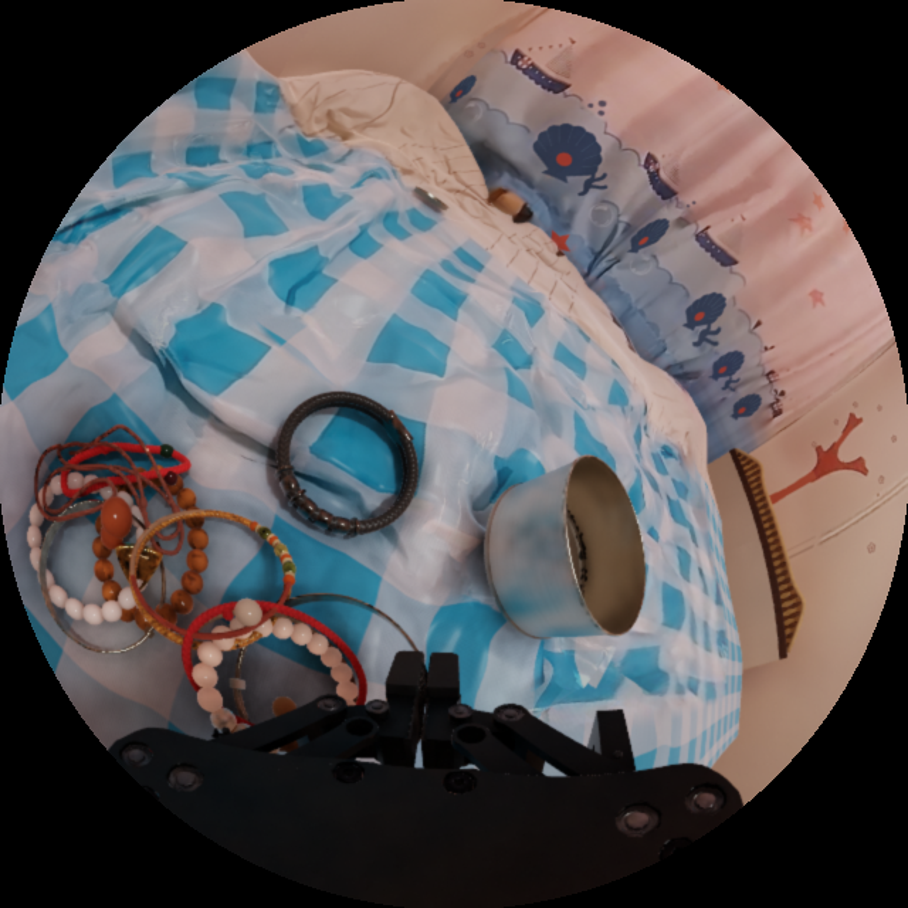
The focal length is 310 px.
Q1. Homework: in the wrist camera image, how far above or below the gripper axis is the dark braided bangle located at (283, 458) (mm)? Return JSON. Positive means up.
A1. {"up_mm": 68}

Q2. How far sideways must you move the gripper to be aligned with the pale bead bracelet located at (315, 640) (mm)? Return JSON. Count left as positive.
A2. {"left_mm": 39}

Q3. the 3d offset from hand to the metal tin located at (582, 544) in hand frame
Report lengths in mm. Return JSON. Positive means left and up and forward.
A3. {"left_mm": -102, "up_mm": 14, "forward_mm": 135}

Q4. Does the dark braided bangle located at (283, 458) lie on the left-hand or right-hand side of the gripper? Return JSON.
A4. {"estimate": "left"}

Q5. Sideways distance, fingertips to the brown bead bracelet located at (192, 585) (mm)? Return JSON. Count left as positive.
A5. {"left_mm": 97}

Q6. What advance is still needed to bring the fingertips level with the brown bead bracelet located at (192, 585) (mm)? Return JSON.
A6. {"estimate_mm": 9}

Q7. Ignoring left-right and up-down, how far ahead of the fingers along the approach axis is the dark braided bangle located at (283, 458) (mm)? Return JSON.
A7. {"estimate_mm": 40}

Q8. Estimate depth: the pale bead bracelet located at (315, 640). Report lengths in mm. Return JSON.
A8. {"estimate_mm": 86}

